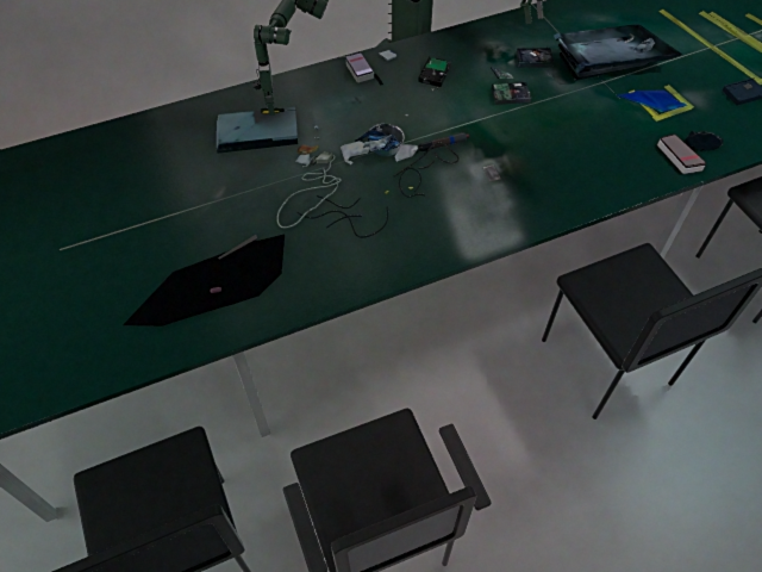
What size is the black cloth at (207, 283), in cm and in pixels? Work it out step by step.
Actual span ~ 49.1 cm
Endpoints: (140, 305), (283, 260)
Apparent span = sqrt((283 - 140)**2 + (305 - 260)**2) = 150 px
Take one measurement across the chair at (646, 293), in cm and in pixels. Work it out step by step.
Actual span ~ 56.0 cm
Endpoints: (627, 249), (681, 372)
Apparent span = sqrt((681 - 627)**2 + (372 - 249)**2) = 134 px
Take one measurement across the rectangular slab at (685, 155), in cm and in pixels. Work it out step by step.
Actual span ~ 17.8 cm
Endpoints: (664, 136), (697, 166)
Apparent span = sqrt((697 - 664)**2 + (166 - 136)**2) = 45 px
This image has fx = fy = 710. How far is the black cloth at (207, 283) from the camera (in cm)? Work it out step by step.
Distance from the camera = focal length * actual span / apparent span = 710 * 49.1 / 150 = 232.4 cm
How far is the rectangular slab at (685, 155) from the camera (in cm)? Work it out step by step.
Distance from the camera = focal length * actual span / apparent span = 710 * 17.8 / 45 = 280.8 cm
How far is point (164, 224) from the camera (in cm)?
252.9
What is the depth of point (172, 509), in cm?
222.6
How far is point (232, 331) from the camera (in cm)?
227.2
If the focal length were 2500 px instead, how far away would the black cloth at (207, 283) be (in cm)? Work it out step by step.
Distance from the camera = focal length * actual span / apparent span = 2500 * 49.1 / 150 = 818.3 cm
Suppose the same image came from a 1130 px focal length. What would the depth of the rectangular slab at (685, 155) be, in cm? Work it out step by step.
Distance from the camera = focal length * actual span / apparent span = 1130 * 17.8 / 45 = 447.0 cm
